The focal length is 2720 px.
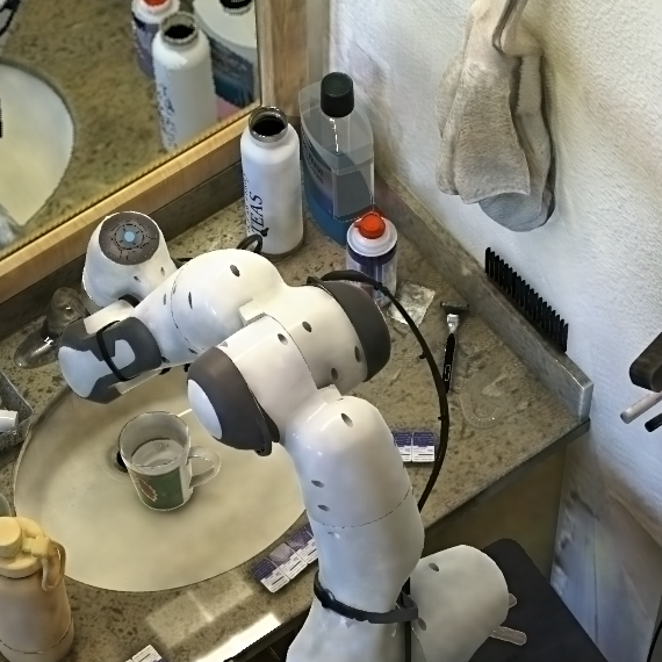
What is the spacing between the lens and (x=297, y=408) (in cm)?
271.2

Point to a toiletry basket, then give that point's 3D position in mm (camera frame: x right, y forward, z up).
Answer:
(24, 424), at (-383, 3399, -117)

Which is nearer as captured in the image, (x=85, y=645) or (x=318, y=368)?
(x=318, y=368)

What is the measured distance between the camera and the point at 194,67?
339.5cm

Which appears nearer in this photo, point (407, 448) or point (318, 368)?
point (318, 368)

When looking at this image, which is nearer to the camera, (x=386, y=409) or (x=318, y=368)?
(x=318, y=368)

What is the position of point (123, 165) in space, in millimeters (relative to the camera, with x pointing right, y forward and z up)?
(-263, 3447, 210)

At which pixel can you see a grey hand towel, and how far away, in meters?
(490, 95), 3.053 meters

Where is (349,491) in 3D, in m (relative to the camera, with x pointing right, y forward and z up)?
(0.018, 2.701, -0.160)

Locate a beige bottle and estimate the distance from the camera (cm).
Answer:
(27, 625), 316.6 cm

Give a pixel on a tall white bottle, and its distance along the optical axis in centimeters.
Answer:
(274, 162), 341.1 centimeters

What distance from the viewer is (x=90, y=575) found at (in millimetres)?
3461

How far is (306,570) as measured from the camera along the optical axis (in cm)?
333.4

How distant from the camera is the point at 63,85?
10.653 feet

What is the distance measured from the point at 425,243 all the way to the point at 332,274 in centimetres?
75.7

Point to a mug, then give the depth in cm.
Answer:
(168, 455), 352.5 cm

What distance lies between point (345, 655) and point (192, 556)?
0.724m

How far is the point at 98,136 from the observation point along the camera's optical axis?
3.367 metres

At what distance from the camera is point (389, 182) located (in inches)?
140.22

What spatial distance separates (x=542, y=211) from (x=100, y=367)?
57.1 centimetres

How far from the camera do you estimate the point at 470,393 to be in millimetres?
3473

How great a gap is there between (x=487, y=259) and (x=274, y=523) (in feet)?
1.431
